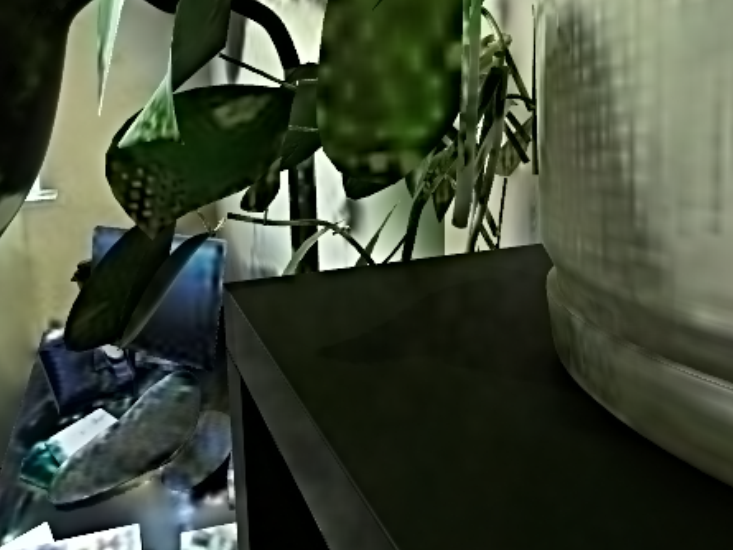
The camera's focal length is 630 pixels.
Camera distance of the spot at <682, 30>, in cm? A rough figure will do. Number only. 16
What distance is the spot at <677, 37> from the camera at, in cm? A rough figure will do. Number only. 16
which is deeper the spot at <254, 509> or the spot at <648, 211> spot at <254, 509>
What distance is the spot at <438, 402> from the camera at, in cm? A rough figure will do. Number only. 23
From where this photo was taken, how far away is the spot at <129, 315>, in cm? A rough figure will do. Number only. 35
